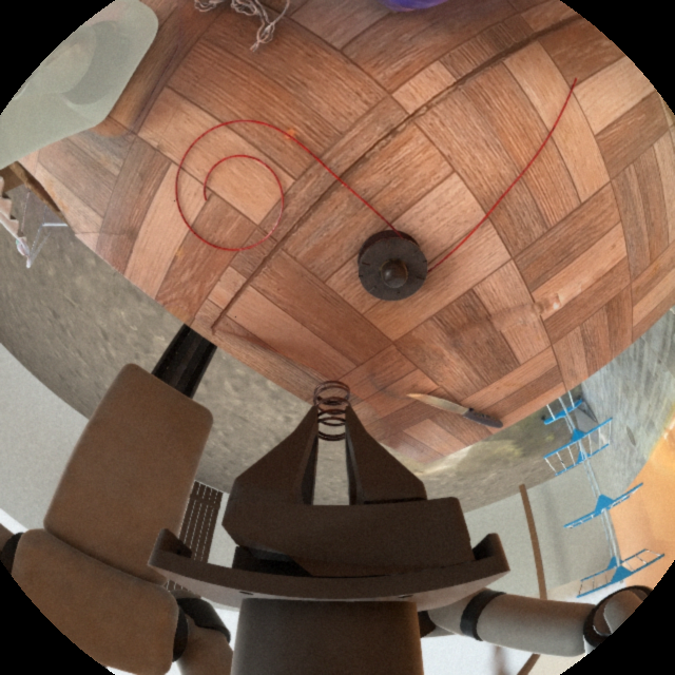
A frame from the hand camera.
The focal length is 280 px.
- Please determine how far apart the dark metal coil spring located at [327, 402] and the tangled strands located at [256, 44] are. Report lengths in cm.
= 25.9
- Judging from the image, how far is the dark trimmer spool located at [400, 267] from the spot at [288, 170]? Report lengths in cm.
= 11.4
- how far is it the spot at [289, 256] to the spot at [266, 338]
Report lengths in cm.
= 10.0
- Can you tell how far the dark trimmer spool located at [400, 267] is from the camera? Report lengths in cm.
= 19.9
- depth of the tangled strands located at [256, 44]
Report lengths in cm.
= 11.3
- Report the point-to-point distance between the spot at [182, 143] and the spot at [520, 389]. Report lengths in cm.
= 48.4
